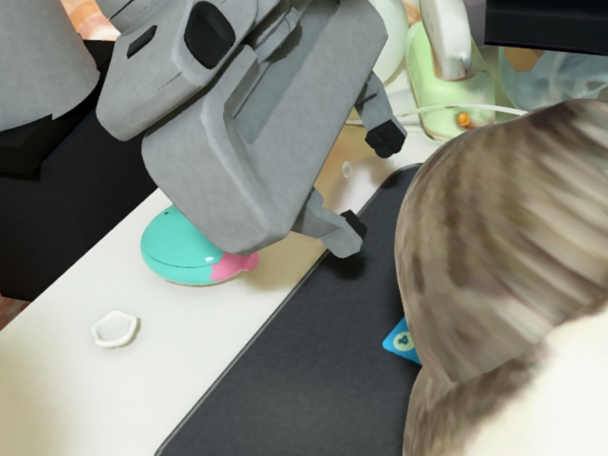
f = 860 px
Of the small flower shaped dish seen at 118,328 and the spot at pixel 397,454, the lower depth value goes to the spot at pixel 397,454.
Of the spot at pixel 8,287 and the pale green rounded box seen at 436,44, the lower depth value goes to the pale green rounded box seen at 436,44.
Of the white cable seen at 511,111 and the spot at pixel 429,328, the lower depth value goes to the spot at pixel 429,328.
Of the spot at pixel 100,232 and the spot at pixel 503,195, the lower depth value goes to the spot at pixel 503,195.
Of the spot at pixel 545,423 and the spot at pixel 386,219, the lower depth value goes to the spot at pixel 545,423.
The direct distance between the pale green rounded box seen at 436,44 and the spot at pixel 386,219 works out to 141 mm.
